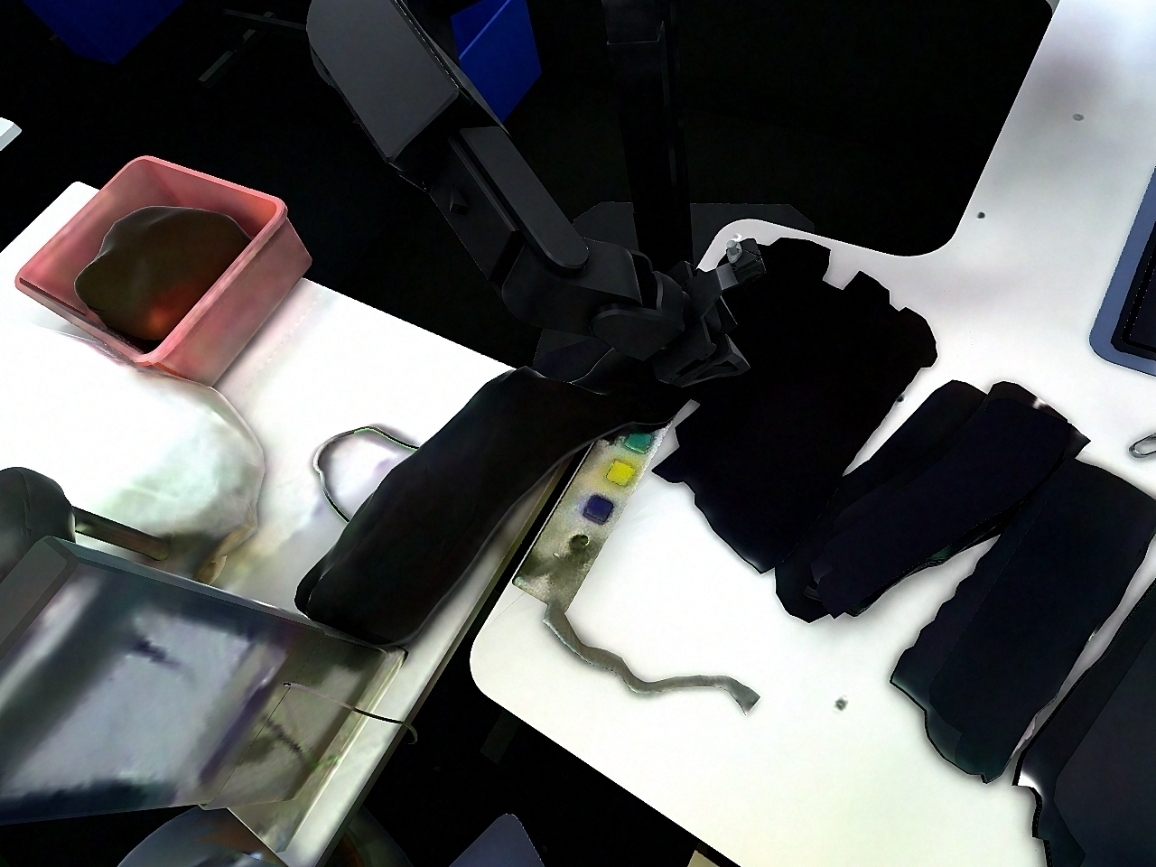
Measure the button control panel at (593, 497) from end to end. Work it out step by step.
Real size ≈ 23.2 cm
Endpoints: (537, 598), (636, 423)
Apparent size = √((636 - 537)² + (598 - 423)²) = 201 px
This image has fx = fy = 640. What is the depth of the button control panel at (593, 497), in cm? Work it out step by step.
Distance from the camera = focal length × real size / apparent size = 640 × 23.2 / 201 = 73.9 cm
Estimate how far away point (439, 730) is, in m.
1.449
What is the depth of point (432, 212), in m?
2.196
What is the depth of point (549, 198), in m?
0.516
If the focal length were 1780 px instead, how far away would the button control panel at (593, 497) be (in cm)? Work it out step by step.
Distance from the camera = focal length × real size / apparent size = 1780 × 23.2 / 201 = 205.5 cm
